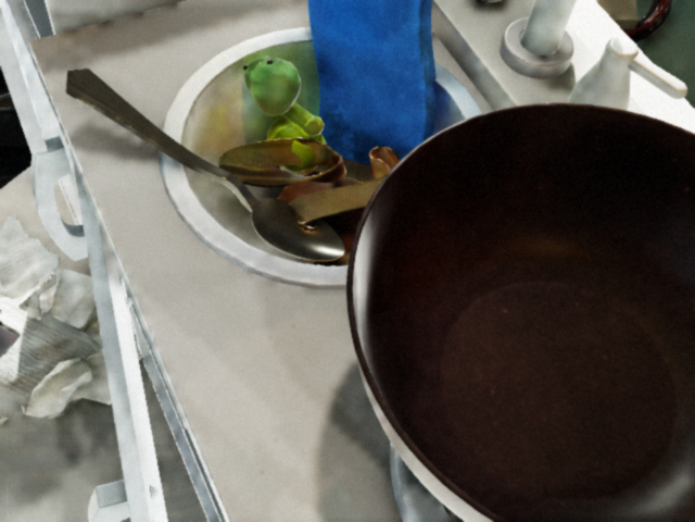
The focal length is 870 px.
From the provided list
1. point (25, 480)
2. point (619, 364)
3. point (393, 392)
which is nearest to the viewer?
point (393, 392)

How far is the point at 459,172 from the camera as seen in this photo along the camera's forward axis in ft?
1.10

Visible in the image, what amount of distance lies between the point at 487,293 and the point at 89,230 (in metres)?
0.26

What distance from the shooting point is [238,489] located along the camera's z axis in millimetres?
332

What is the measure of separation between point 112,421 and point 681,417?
23.71 inches

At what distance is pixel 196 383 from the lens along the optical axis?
1.163ft

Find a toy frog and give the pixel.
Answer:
(274, 90)

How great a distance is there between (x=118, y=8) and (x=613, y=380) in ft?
1.03

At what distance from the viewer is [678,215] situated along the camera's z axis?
343mm

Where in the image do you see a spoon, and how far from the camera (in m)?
(279,236), 0.424 m

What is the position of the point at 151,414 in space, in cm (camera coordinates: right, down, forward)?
(-18.4, 14.4, 82.0)

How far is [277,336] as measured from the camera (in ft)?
1.21

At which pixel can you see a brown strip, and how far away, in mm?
(302, 211), 430 mm

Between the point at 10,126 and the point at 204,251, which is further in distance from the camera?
the point at 10,126

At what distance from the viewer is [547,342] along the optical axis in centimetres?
34.3

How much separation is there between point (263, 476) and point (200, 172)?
0.493 ft

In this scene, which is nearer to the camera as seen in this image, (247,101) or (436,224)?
(436,224)

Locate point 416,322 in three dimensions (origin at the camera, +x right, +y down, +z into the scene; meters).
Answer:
(0.027, 0.024, 0.337)

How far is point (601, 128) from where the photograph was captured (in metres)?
0.33

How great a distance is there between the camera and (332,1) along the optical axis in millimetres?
444
